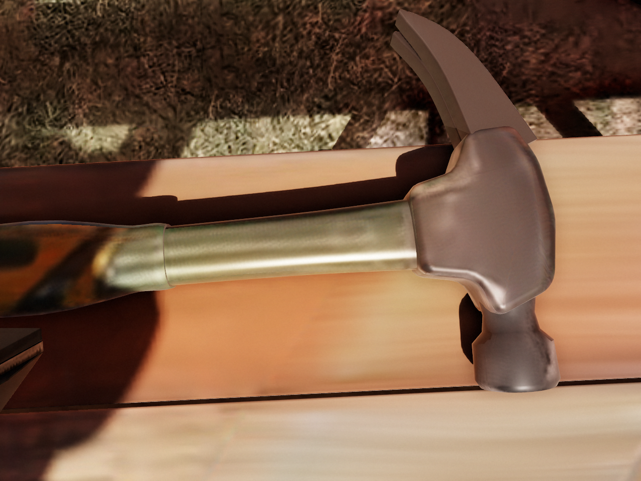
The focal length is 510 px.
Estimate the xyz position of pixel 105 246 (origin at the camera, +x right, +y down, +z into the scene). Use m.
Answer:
(-0.075, 0.002, 0.179)

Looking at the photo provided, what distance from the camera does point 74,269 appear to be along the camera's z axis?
0.585 ft

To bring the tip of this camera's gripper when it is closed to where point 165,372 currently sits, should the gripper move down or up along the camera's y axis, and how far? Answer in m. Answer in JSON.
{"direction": "down", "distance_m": 0.075}

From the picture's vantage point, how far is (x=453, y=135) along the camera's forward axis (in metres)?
0.20

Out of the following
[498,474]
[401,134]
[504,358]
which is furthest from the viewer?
[401,134]

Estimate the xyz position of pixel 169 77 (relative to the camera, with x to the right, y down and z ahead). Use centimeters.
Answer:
(-27.0, -29.1, 91.5)

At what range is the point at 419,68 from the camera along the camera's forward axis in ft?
0.66

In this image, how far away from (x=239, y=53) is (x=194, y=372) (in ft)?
2.69

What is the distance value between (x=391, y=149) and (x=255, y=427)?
122mm

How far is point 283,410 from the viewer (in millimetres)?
199

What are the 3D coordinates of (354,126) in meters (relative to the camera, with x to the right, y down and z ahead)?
(0.060, -0.200, 0.899)

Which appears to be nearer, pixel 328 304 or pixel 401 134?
pixel 328 304

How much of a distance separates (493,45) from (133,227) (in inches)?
34.74

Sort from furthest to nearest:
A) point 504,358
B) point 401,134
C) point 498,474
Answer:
point 401,134
point 498,474
point 504,358

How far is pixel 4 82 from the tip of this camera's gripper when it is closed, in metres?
0.94

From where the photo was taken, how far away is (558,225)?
20.3 centimetres

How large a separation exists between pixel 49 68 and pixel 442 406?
0.97 metres

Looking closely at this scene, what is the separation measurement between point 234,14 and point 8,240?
2.784ft

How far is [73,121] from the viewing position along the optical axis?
0.91 meters

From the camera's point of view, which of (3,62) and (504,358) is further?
(3,62)

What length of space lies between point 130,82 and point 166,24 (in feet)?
0.41

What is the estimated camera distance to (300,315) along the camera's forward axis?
0.20 m

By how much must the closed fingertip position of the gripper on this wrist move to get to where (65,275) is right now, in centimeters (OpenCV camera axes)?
(-0.2, 3.5, 2.5)

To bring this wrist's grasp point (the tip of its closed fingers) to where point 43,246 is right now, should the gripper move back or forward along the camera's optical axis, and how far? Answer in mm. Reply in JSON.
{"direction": "forward", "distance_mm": 26}

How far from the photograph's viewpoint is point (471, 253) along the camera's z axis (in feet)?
0.58

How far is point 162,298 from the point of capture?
0.666ft

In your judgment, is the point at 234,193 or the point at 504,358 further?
the point at 234,193
